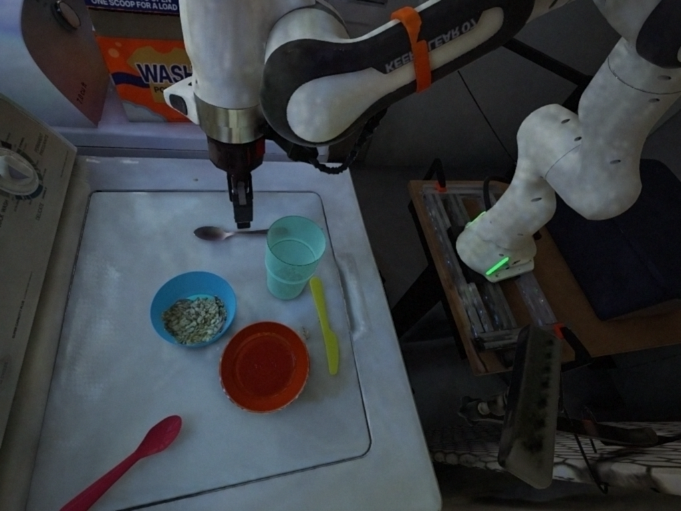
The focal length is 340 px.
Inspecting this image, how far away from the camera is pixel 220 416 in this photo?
19.07 inches

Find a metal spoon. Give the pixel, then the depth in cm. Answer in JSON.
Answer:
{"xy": [214, 236], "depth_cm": 62.6}

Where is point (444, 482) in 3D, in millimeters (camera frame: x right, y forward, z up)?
(338, 1109, -736)

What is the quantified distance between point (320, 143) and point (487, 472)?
4.101 ft

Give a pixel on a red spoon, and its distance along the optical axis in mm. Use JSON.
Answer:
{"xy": [81, 503], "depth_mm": 404}

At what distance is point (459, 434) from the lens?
1074 mm

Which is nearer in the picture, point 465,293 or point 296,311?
point 296,311

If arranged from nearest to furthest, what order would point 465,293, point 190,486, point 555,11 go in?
point 190,486 → point 465,293 → point 555,11

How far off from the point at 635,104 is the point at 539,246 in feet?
2.11

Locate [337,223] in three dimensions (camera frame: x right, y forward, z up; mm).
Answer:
(-6, 718, 68)

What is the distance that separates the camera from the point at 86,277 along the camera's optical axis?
547 mm

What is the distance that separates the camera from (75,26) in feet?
2.33

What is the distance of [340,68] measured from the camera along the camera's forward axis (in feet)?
0.94

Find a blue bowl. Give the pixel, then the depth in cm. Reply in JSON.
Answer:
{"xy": [212, 281], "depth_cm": 55.1}

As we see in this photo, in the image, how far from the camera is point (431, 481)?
506 millimetres

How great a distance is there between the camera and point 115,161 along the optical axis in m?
0.67

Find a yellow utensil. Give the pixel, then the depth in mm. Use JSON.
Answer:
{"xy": [330, 344], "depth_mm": 571}

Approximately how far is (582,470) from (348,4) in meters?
1.63

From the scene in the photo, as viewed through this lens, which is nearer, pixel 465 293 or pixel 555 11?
pixel 465 293

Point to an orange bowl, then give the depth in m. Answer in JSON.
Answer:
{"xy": [262, 374], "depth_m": 0.506}

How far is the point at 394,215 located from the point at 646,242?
49.38 inches

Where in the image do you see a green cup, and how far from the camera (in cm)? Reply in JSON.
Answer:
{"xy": [296, 253], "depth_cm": 59.0}

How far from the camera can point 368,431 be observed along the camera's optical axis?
53.5 cm
